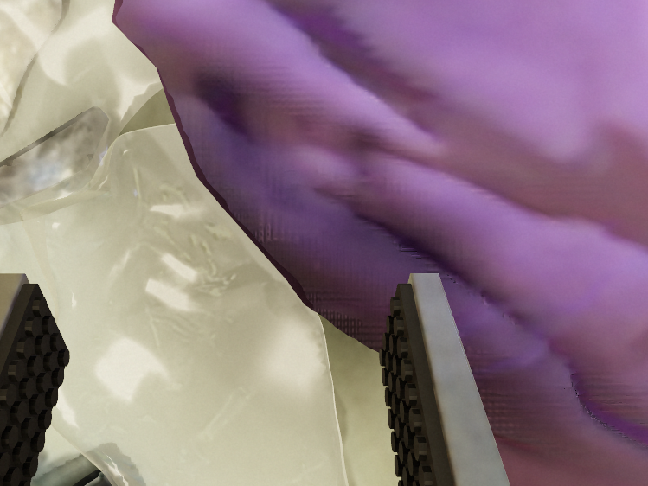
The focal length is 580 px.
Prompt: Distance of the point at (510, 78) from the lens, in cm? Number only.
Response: 13.6

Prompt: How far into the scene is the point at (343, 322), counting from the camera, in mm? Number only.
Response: 178

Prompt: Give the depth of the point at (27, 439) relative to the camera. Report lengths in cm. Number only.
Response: 8.6

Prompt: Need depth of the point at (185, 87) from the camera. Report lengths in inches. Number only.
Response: 6.3

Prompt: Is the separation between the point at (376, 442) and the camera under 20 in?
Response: yes

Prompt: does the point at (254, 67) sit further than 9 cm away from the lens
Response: yes

